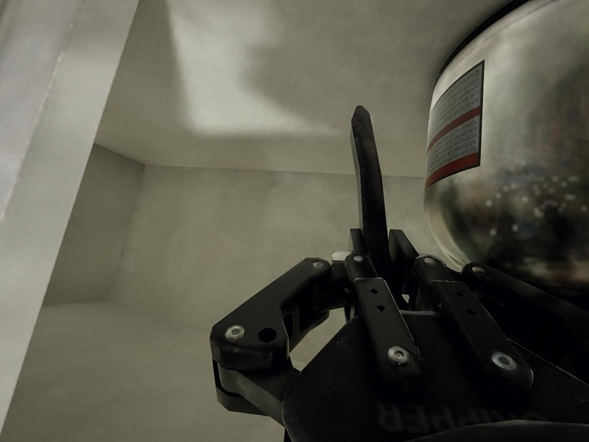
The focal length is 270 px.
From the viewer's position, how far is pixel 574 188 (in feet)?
0.292

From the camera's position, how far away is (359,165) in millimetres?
154

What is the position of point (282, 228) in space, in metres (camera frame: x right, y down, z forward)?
(-0.017, 0.009, 0.414)

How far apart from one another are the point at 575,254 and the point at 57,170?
195 mm

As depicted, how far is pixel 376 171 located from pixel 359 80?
0.274ft

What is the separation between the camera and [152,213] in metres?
0.525

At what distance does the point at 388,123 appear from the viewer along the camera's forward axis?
0.779 ft

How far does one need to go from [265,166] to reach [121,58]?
23.1 cm

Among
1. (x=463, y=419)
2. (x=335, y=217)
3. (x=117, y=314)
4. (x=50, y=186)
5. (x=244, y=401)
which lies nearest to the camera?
(x=463, y=419)

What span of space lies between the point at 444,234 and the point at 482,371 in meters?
0.094

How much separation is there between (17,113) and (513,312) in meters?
0.205

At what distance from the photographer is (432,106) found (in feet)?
0.555

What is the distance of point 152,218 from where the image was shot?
52.2cm

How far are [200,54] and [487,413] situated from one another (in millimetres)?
242

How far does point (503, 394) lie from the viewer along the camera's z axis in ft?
0.203

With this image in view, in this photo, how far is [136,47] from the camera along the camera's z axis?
20.5cm

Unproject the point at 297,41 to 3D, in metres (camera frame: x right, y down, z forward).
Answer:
(0.002, -0.113, 0.168)

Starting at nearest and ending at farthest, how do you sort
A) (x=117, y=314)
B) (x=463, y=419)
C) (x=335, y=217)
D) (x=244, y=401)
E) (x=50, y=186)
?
(x=463, y=419)
(x=244, y=401)
(x=50, y=186)
(x=335, y=217)
(x=117, y=314)

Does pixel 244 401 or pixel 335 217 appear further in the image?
pixel 335 217

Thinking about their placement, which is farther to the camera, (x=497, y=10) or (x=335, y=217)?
(x=335, y=217)

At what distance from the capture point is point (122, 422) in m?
0.202

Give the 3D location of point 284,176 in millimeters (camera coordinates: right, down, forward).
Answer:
(-15, -73, 430)

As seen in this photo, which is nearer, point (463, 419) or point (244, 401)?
point (463, 419)
